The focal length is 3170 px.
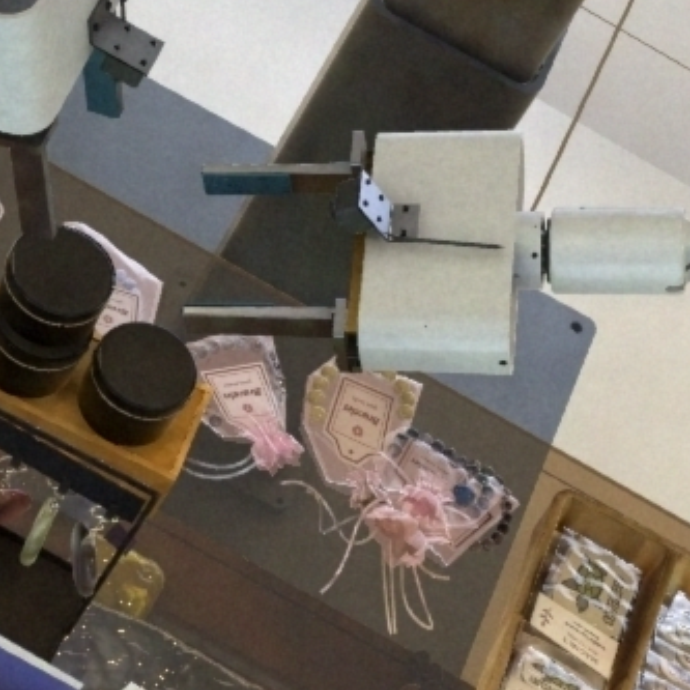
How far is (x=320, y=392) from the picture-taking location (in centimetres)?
210.1

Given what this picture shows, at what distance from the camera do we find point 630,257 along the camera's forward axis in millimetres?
1832

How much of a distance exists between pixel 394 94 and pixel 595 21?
131.6cm

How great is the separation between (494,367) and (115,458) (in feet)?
0.95

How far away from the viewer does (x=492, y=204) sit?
73.12 inches

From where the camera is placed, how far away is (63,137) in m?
2.87

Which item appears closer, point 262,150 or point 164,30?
point 262,150

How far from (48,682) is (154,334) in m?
0.36

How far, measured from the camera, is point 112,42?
175.2cm

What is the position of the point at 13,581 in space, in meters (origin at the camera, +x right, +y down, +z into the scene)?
(-0.205, 0.146, 1.964)

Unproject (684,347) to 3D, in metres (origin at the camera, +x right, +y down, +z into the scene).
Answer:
(0.365, 0.002, 3.395)

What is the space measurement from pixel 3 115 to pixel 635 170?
186.8 cm

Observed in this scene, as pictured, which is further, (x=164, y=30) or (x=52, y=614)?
(x=164, y=30)

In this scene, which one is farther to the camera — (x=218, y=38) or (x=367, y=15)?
(x=218, y=38)

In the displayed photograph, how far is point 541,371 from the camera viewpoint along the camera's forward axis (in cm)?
291.9

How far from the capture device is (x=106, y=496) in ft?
5.99

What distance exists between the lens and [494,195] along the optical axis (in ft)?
6.11
